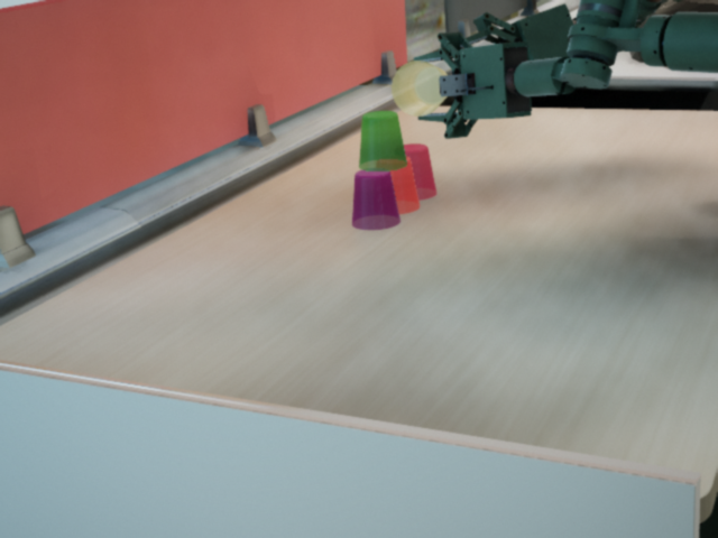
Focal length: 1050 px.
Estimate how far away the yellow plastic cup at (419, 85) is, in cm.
148.1
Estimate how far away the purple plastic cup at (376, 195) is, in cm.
162.9
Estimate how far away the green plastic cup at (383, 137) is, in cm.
169.8
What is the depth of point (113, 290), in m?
1.456
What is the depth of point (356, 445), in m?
0.921
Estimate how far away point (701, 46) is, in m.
1.080
